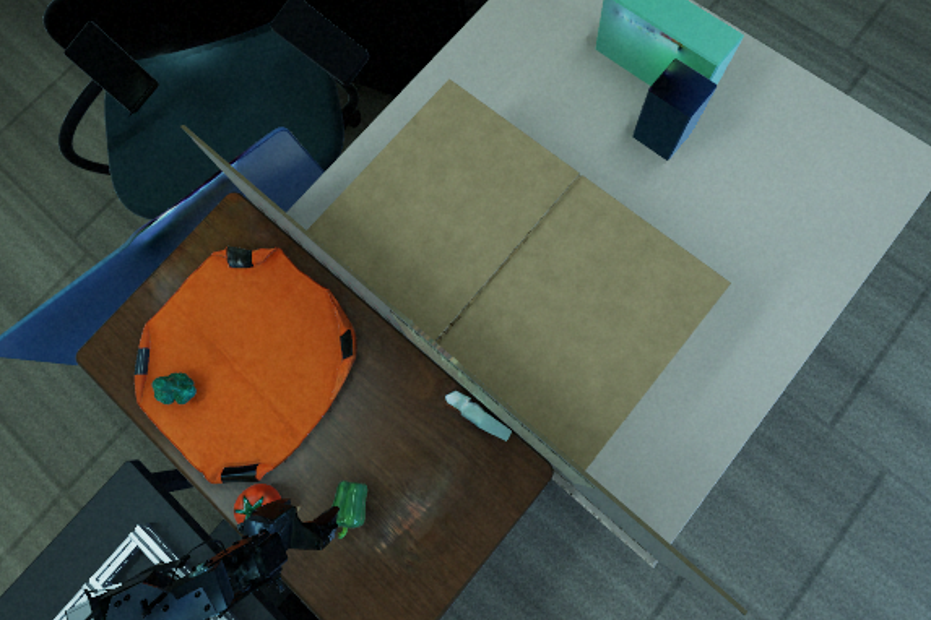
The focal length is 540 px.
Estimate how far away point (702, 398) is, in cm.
84.1
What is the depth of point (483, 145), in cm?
78.0
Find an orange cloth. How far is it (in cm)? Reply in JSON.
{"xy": [254, 333], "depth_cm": 79.1}
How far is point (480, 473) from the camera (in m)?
0.728
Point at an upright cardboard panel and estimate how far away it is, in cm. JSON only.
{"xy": [540, 437], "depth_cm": 57.6}
